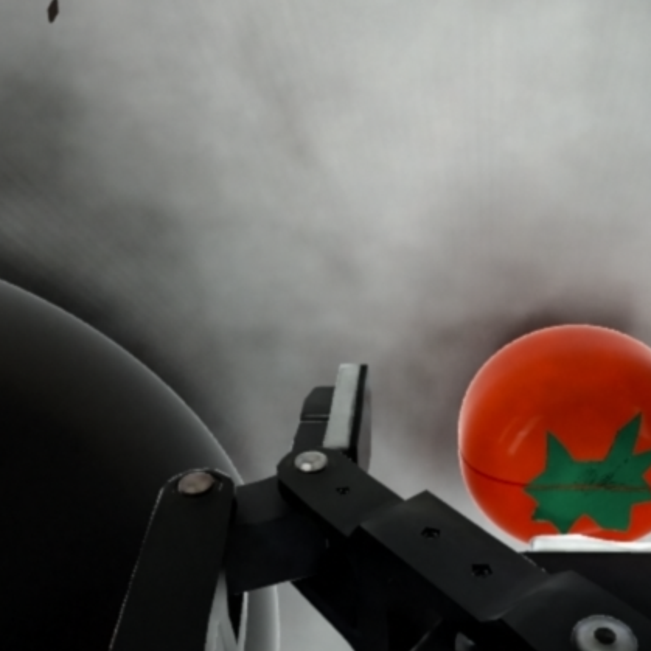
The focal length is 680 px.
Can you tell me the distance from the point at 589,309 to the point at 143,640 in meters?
0.141

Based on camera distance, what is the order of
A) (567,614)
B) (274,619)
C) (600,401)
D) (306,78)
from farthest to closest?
(274,619) > (306,78) > (600,401) > (567,614)

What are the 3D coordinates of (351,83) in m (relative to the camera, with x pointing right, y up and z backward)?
(0.007, 0.056, -0.165)

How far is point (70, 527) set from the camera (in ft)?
0.431

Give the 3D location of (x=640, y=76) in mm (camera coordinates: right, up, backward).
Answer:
(72, 56, -155)

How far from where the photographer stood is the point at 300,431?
0.439 ft

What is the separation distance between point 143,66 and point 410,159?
0.217ft

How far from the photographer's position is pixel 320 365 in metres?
0.196

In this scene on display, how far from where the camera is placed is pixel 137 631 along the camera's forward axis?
0.084m

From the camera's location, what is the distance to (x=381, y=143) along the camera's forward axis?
0.169 metres

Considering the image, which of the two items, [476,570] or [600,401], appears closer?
[476,570]

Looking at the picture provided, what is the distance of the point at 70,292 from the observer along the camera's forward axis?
0.196 m

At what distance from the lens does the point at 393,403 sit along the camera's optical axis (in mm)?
198

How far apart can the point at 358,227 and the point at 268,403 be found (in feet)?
0.196

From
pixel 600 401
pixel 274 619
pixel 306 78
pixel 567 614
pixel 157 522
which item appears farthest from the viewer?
pixel 274 619

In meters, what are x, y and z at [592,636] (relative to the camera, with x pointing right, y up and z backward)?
(0.028, -0.032, -0.067)

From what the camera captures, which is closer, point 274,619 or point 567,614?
point 567,614

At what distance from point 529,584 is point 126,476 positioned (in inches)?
3.91

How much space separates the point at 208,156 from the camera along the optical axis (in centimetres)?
17.6

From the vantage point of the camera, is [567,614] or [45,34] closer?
[567,614]

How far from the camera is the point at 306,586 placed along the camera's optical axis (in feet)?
0.375

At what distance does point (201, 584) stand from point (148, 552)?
1.1cm

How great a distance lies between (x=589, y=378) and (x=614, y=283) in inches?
1.57
